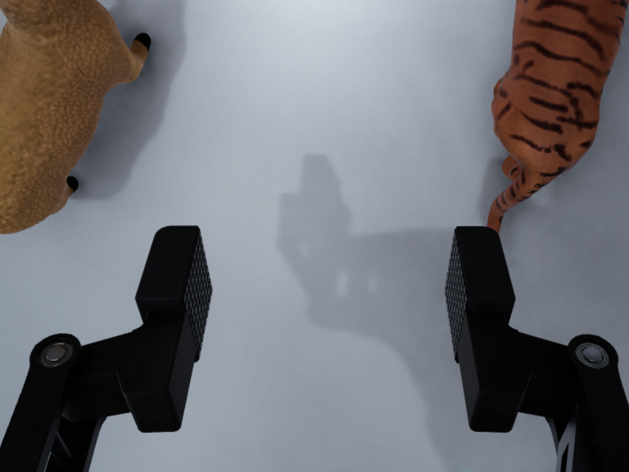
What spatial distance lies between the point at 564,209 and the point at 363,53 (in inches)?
3.01

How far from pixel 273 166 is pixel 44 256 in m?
0.088

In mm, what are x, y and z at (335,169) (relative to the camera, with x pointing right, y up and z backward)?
(6, 21, -199)

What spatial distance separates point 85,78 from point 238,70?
0.168 ft

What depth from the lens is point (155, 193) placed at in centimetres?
21.1

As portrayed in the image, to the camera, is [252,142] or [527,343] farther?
[252,142]

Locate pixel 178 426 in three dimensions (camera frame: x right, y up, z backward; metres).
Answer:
(-0.022, -0.031, -0.107)

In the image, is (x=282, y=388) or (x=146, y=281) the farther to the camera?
(x=282, y=388)

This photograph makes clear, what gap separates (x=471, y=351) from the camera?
0.104 metres

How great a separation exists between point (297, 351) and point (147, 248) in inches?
2.43

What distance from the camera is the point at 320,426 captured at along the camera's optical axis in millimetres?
231

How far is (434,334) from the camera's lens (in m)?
0.213

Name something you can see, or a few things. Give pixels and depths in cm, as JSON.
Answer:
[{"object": "orange tiger toy", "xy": [535, 133], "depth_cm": 13.8}, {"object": "tan animal toy", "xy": [17, 123], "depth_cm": 15.3}]

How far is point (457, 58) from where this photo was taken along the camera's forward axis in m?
0.183

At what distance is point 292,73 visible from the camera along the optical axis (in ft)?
0.629

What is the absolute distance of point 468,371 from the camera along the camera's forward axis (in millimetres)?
106

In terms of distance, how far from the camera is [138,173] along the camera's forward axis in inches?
8.26

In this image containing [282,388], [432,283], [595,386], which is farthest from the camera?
[282,388]
